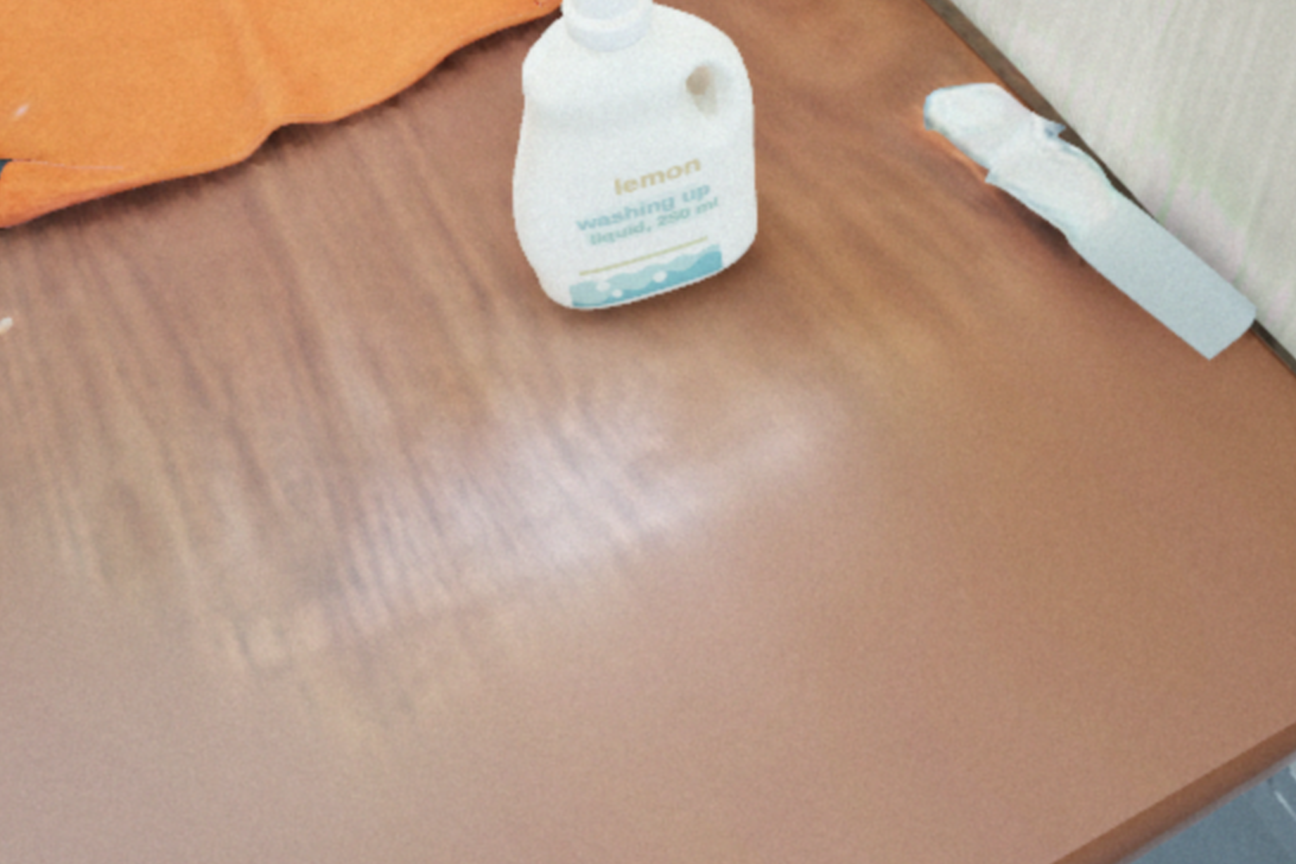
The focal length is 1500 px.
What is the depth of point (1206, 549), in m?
0.32
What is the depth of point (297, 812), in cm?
29.6
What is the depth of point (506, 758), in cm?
30.0
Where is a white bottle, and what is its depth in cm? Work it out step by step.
Position in the image: (661, 153)
Opposite edges: (515, 161), (752, 151)
Apparent size = √((752 − 515)² + (161 − 151)²) = 237 px
True size ≈ 5.4 cm
Depth = focal length × true size / apparent size = 1500 × 5.4 / 237 = 34.2 cm
